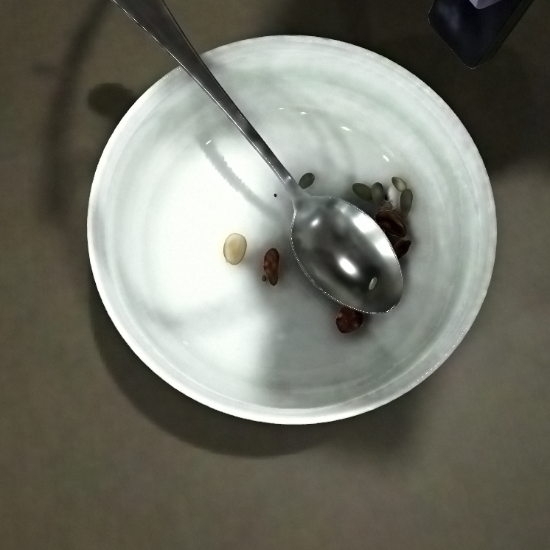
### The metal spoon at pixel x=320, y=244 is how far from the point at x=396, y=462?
~4.2 inches.

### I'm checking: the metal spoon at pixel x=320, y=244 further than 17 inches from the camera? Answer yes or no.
No.

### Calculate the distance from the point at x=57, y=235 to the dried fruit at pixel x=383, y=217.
~6.4 inches.

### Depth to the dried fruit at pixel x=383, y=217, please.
~11.2 inches.

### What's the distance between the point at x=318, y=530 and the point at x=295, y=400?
~2.6 inches.

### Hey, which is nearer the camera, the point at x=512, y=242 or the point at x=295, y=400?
The point at x=295, y=400.

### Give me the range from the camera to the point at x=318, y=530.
~10.9 inches.

